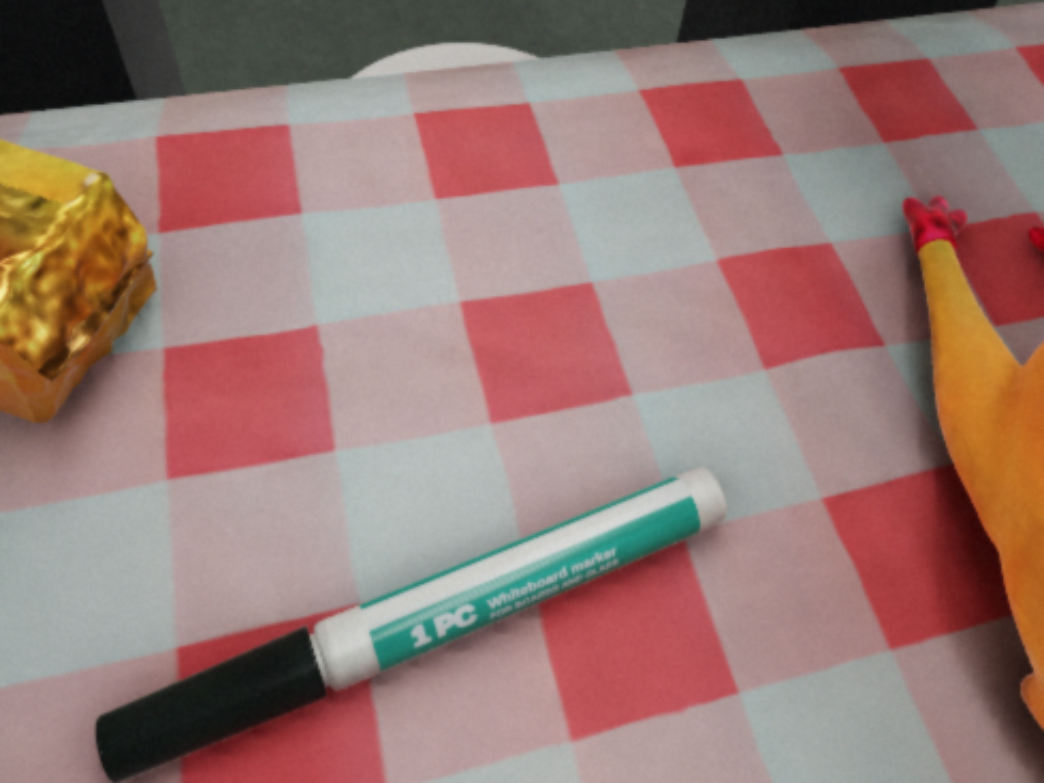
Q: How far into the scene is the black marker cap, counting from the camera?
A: 19.2 cm.
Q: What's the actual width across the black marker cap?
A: 1.5 cm.
